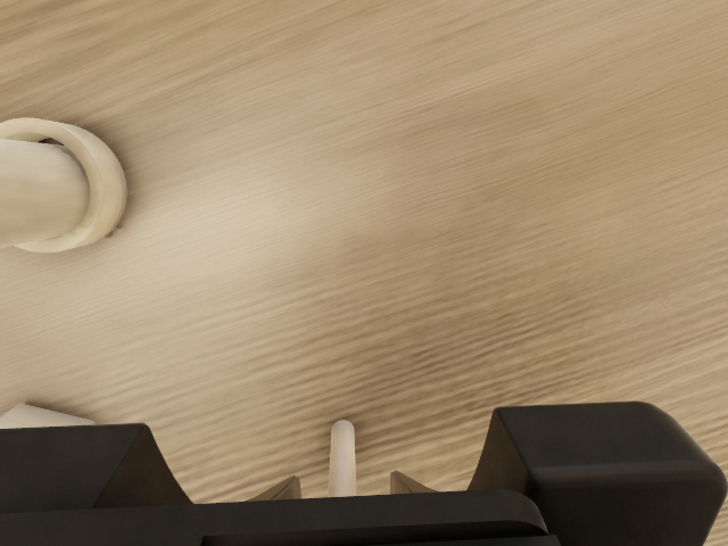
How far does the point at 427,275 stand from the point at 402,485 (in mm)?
75

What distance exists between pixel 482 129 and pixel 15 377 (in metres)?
0.196

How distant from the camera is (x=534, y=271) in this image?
17.1cm

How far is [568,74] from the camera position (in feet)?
0.515

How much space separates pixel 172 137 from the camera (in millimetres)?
156

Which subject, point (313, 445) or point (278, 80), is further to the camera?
point (313, 445)

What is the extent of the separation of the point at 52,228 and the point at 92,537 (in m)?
0.123

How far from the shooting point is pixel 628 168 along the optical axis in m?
0.165

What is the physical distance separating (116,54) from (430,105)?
10.6 cm

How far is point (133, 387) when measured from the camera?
17.5cm

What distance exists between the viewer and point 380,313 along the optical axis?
173 mm

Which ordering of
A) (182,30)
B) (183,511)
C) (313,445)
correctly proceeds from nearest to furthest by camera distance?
(183,511), (182,30), (313,445)

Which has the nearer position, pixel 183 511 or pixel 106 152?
pixel 183 511

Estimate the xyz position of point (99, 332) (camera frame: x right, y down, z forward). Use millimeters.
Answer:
(-99, 22, 170)

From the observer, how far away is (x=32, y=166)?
12.1 centimetres

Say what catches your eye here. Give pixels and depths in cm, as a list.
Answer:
- thin wooden stick (346, 480): 14.5 cm
- wooden ring (101, 203): 14.4 cm

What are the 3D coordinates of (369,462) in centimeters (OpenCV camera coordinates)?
(0.2, 7.8, 18.6)

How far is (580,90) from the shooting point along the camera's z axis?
0.158 meters
